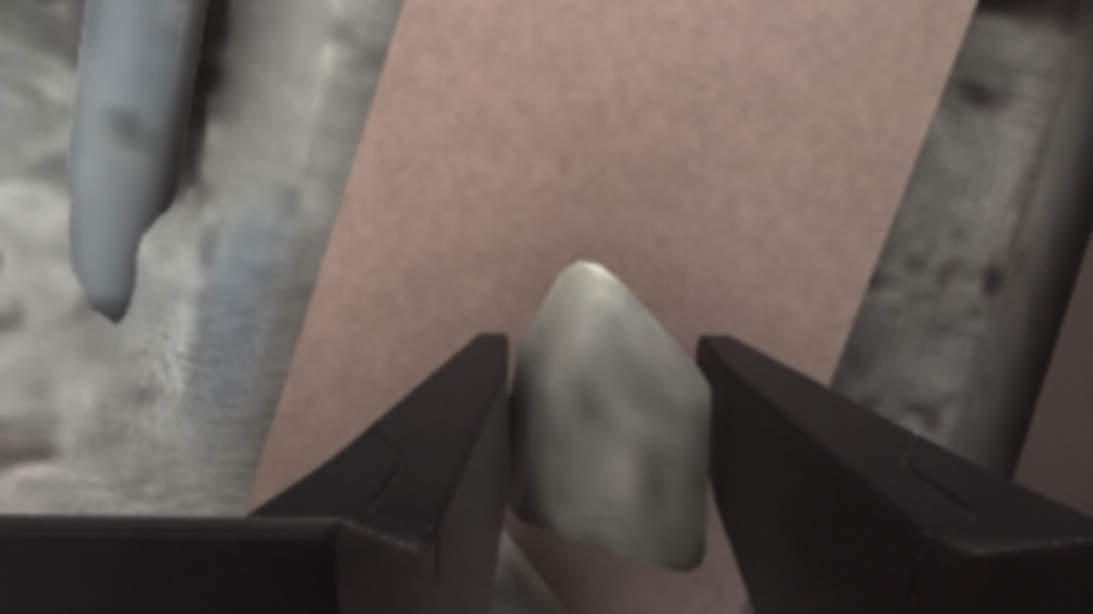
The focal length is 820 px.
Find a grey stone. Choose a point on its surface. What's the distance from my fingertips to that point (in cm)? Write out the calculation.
Where the fingertips would meet: pixel (587, 372), depth ≈ 11.2 cm
Grey stone: pixel (570, 424), depth ≈ 9.7 cm
Ahead = object depth − fingertip depth = 9.7 − 11.2 = -1.5 cm
Right of the fingertips ≈ -0.3 cm
Down from the fingertips ≈ 0.3 cm
Straight-line distance = √(ahead² + right² + down²) = √((-1.5)² + (-0.3)² + 0.3²) = 1.6 cm
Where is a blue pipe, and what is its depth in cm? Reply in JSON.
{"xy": [107, 164], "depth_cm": 14.2}
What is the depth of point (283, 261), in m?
0.15
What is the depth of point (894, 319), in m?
0.16
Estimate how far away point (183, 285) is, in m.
0.15
